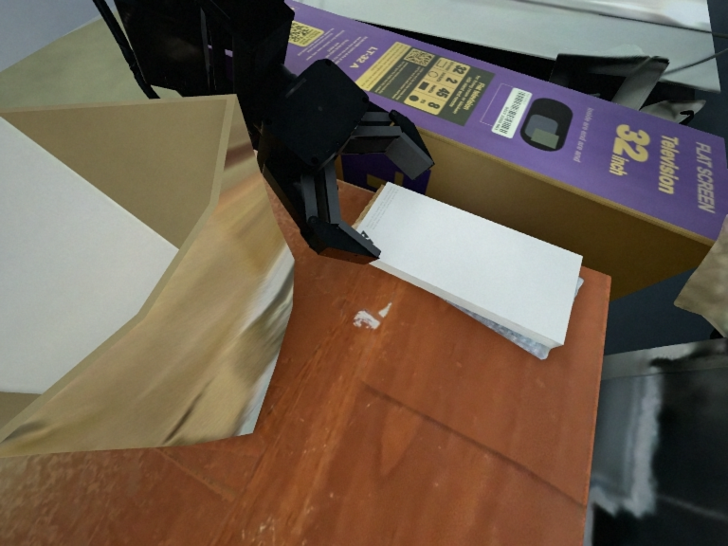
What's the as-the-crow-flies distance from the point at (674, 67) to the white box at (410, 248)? 64.8 cm.
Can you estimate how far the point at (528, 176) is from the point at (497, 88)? 11.8 cm.
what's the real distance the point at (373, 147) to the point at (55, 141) 19.4 cm.
